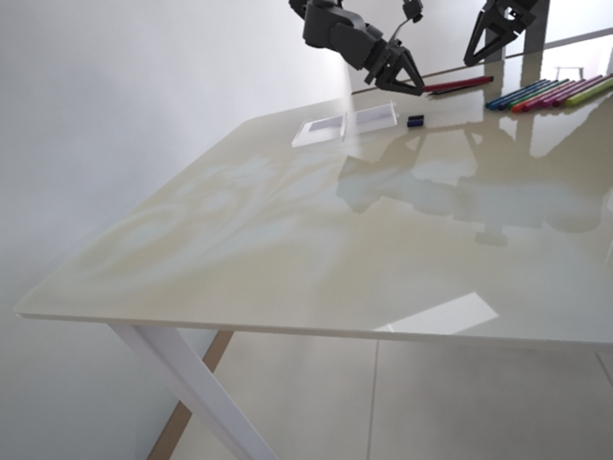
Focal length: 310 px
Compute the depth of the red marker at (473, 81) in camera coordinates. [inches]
20.9
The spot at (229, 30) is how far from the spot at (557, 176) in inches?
60.2
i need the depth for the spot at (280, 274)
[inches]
12.2
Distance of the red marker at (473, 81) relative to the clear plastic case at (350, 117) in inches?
9.9
